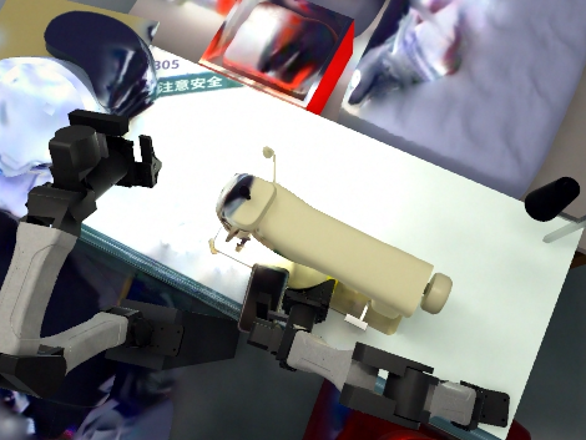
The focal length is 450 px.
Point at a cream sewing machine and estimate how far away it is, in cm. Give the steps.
Position in the image: (348, 261)
Edge pixels: (224, 184), (407, 317)
Size in pixels = √((407 − 224)² + (317 − 184)²) = 226 px
Physical size ≈ 43.8 cm
Distance = focal length × physical size / size in pixels = 450 × 43.8 / 226 = 87.2 cm
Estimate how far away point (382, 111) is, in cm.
118.6
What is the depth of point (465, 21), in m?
1.227
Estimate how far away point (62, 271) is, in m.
1.214
